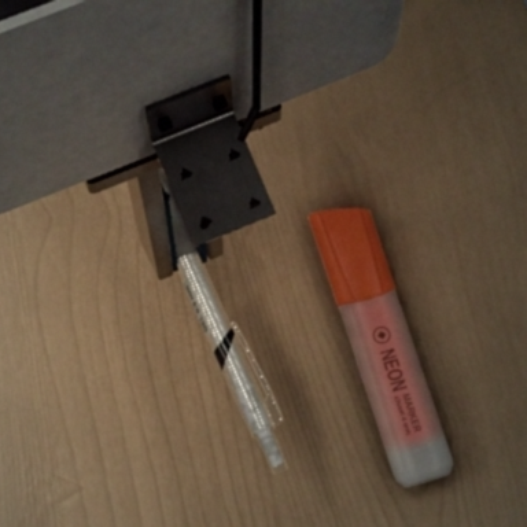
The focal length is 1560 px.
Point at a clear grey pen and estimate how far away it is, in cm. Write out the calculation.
Location: (218, 327)
Endpoints: (210, 342), (238, 329)
Size in the image = √((238 − 210)² + (342 − 329)²) = 31 px
Actual size ≈ 1.2 cm
Distance = focal length × actual size ÷ size in the image = 1560 × 1.2 ÷ 31 = 60.4 cm
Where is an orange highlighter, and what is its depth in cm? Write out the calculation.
Location: (426, 456)
Endpoints: (367, 300), (427, 481)
Size in the image = √((427 − 367)² + (481 − 300)²) = 191 px
Actual size ≈ 7.6 cm
Distance = focal length × actual size ÷ size in the image = 1560 × 7.6 ÷ 191 = 62.1 cm
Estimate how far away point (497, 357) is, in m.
0.64
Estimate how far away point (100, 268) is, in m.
0.65
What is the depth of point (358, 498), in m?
0.62
